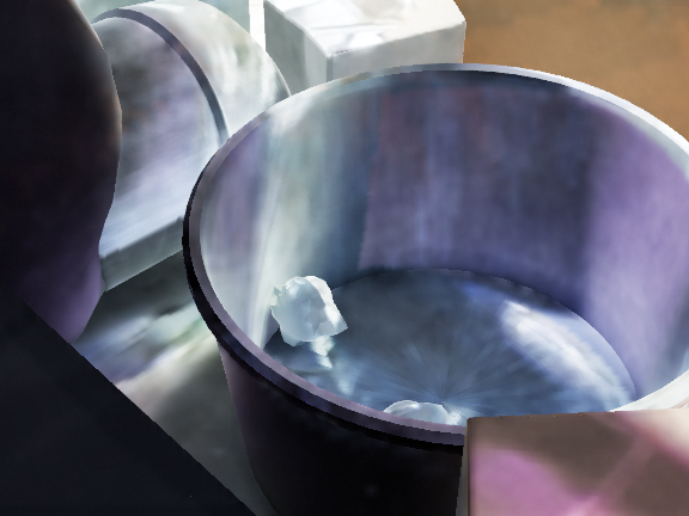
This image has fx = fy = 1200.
Which has the larger distance to the camera, the spot at (444,272) or the spot at (203,194)? The spot at (444,272).
Which is nearer to us in this shot, the spot at (580,170) or the spot at (142,419)? The spot at (142,419).
Please report the distance between the lens and the spot at (175,121). Use m. 0.646m.
